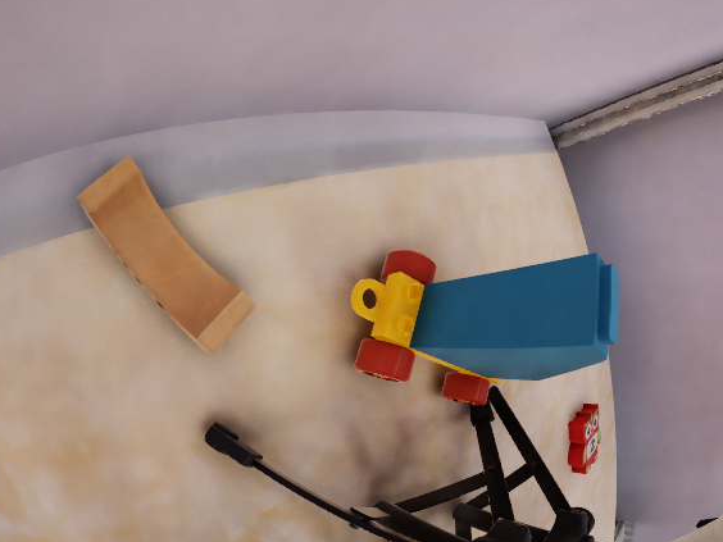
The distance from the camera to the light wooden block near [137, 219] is 11.7 cm.
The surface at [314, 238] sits 17.4 cm from the camera.
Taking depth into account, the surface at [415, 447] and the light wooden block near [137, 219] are 18.5 cm apart.
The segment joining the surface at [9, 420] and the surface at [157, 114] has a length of 14.4 cm.
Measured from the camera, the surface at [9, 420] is 8.3 cm away.
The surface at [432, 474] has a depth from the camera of 19.3 cm.
